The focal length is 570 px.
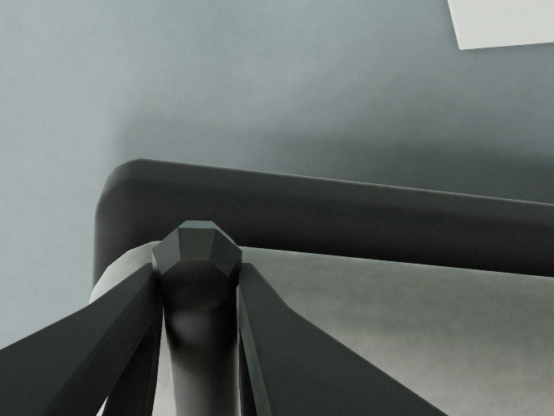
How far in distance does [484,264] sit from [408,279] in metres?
0.071

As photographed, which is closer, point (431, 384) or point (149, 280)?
point (149, 280)

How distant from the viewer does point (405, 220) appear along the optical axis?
0.319 metres

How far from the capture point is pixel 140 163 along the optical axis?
318 mm

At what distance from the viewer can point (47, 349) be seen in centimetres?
7.3

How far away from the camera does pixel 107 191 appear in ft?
0.982

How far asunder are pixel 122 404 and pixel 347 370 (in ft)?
0.185

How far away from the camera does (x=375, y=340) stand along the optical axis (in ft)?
0.809

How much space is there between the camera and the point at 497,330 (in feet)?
0.855

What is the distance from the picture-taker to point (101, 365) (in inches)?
3.05

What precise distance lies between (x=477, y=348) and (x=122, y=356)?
203mm

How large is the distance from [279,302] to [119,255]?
0.218 meters

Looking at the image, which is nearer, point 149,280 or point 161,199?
point 149,280

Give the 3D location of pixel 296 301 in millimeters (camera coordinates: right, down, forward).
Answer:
(8, 40, 248)

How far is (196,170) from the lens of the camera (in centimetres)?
32.1

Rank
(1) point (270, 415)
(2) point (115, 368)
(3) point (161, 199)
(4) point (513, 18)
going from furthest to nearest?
(4) point (513, 18)
(3) point (161, 199)
(2) point (115, 368)
(1) point (270, 415)

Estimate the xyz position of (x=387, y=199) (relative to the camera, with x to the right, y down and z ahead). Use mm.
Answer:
(63, -5, 332)
